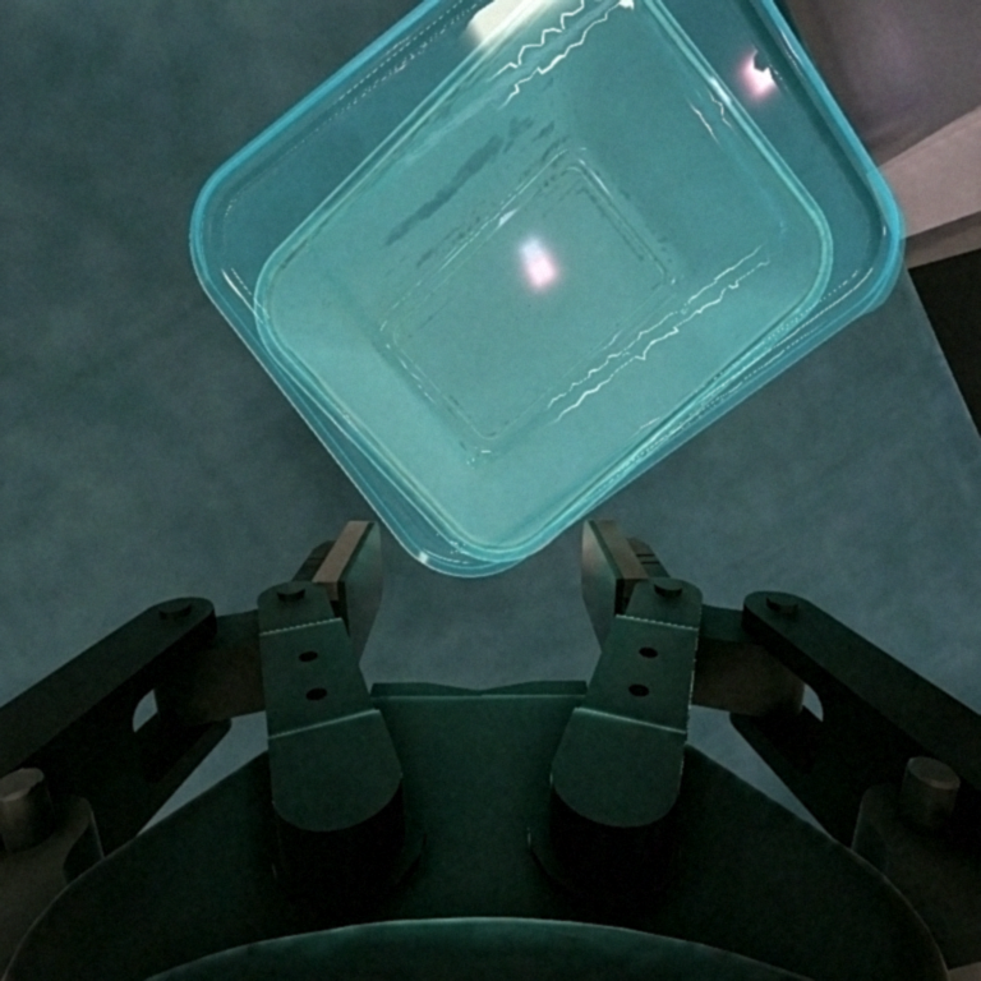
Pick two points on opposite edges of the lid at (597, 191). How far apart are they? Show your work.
Actual size ~ 14.1 cm
Edges: (294, 407), (801, 47)
Apparent size = sqrt((801 - 294)**2 + (407 - 47)**2) = 622 px
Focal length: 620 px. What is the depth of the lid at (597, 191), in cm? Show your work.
Distance = focal length * actual size / apparent size = 620 * 14.1 / 622 = 14.1 cm
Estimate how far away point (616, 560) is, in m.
0.128
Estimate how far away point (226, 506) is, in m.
0.241
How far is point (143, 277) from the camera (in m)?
0.227
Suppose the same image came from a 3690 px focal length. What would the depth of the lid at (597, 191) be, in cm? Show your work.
Distance = focal length * actual size / apparent size = 3690 * 14.1 / 622 = 83.6 cm
